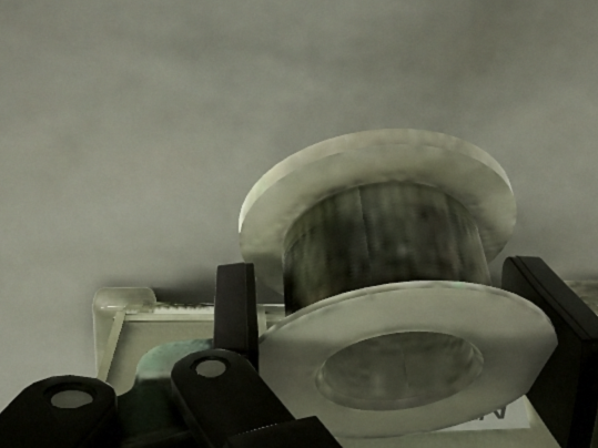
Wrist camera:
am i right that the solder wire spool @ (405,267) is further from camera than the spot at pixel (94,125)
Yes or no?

No.

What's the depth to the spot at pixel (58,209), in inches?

10

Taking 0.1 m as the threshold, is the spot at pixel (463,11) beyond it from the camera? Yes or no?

Yes.

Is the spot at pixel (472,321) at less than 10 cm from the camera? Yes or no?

No.

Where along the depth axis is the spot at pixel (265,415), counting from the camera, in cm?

10

